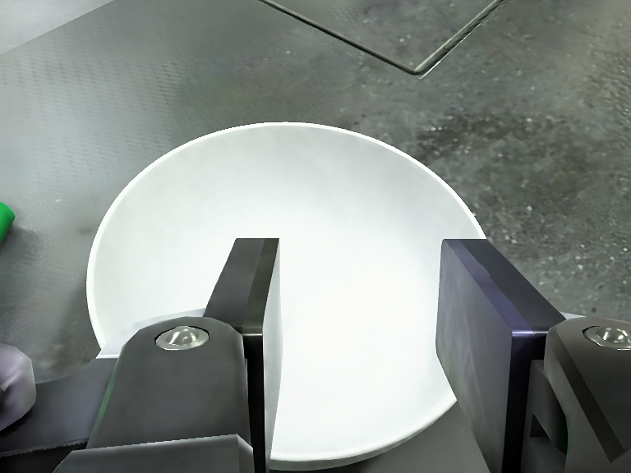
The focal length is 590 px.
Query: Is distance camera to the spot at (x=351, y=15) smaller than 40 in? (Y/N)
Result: Y
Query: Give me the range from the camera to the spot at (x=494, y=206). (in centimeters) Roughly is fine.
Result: about 37 cm
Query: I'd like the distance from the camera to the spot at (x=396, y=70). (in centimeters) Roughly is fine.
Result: about 45 cm
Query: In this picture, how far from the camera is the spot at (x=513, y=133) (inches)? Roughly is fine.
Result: about 16 in
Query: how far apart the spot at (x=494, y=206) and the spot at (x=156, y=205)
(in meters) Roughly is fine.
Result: about 0.21 m
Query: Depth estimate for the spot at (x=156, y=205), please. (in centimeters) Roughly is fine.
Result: about 29 cm
